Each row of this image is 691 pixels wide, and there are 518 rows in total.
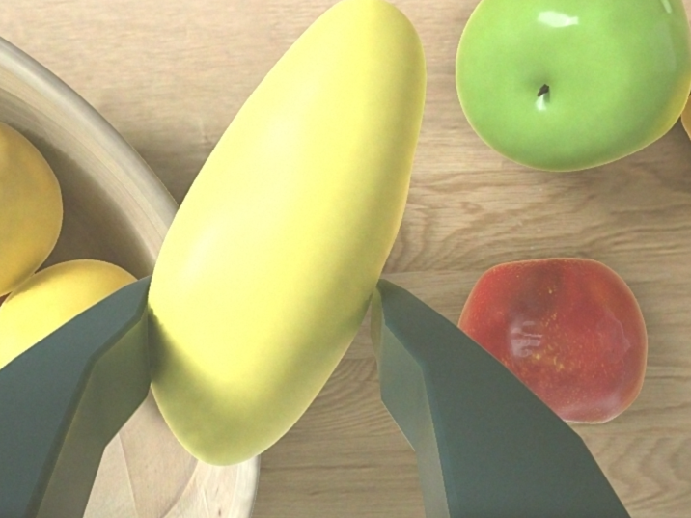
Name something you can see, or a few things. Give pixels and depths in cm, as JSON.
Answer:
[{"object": "green apple", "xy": [617, 59], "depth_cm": 20.6}, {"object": "mango", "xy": [267, 265], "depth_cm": 12.9}]

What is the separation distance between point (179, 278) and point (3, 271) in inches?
5.29

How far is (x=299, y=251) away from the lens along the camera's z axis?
0.425 feet

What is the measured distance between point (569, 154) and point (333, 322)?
133 millimetres

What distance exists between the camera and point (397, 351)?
13.2 centimetres

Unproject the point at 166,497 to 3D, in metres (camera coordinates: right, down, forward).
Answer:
(-0.085, 0.113, 0.296)

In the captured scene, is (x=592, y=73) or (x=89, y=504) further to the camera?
(x=89, y=504)

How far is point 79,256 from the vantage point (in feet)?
0.997

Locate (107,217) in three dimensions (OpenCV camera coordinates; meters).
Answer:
(-0.108, -0.019, 0.278)

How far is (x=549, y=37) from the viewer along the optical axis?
0.212 metres

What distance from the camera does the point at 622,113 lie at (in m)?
0.214

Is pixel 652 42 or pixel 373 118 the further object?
pixel 652 42

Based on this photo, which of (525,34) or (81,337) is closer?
(81,337)

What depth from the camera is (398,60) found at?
13.9 centimetres

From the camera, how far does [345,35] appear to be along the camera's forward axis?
13.5 centimetres

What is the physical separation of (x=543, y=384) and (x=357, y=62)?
172 mm

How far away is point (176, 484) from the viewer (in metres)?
0.293

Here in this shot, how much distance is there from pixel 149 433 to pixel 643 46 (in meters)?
0.268
